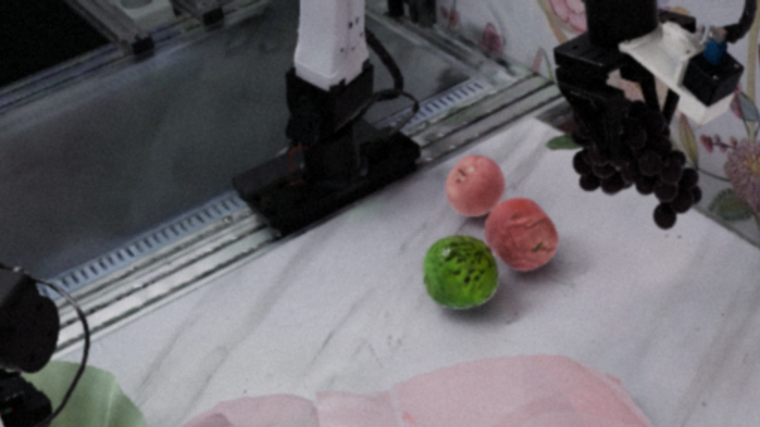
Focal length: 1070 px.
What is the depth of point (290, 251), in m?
1.147
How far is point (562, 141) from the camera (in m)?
0.991
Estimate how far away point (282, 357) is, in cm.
103.3
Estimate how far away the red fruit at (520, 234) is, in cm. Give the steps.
Real size ≈ 7.5 cm
Endpoints: (494, 207), (547, 261)
Size in pixels = √((547 − 494)² + (261 − 207)²) = 76 px
Depth = focal length × real size ÷ size in pixels = 1070 × 7.5 ÷ 76 = 105.6 cm
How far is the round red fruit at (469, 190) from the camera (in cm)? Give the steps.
Real size ≈ 6.5 cm
Endpoints: (452, 208), (496, 164)
Size in pixels = √((496 − 452)² + (208 − 164)²) = 62 px
Depth = focal length × real size ÷ size in pixels = 1070 × 6.5 ÷ 62 = 112.2 cm
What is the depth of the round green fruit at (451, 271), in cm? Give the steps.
Real size ≈ 7.3 cm
Endpoints: (422, 271), (498, 271)
Size in pixels = 498 − 422 = 76 px
Depth = focal length × real size ÷ size in pixels = 1070 × 7.3 ÷ 76 = 102.8 cm
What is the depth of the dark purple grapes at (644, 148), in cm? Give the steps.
Real size ≈ 8.0 cm
Endpoints: (601, 188), (668, 126)
Size in pixels = √((668 − 601)² + (188 − 126)²) = 91 px
Depth = focal length × real size ÷ size in pixels = 1070 × 8.0 ÷ 91 = 94.1 cm
